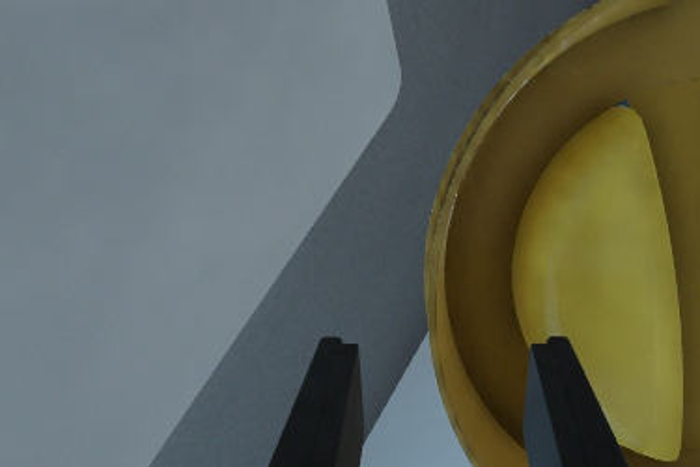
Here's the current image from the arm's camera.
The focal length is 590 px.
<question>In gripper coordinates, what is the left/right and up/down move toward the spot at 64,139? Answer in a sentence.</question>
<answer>It's 246 mm left and 32 mm down.</answer>
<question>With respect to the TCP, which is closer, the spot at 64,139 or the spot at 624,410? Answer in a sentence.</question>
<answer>The spot at 624,410 — that one's closer.</answer>
